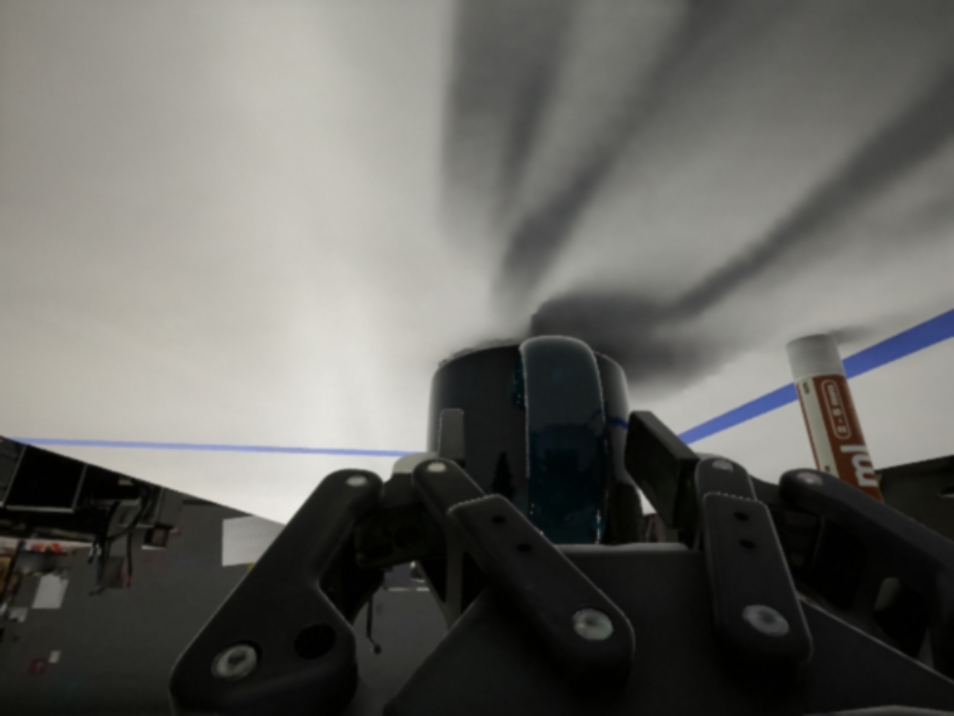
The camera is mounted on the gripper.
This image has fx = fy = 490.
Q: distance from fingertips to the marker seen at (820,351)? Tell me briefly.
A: Approximately 11.8 cm.
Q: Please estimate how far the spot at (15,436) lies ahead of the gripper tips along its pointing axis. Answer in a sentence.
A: It's 20.2 cm.
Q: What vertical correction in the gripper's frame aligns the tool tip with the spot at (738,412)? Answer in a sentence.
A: Go 4.3 cm down.
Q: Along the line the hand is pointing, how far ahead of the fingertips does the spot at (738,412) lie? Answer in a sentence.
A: The spot at (738,412) is 11.3 cm ahead.
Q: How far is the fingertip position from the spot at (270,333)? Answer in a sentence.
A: It measures 11.6 cm.
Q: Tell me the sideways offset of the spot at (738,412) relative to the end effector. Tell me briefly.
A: Estimate: 14.3 cm right.
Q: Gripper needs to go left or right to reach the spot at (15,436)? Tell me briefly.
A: Left, judging by the image.
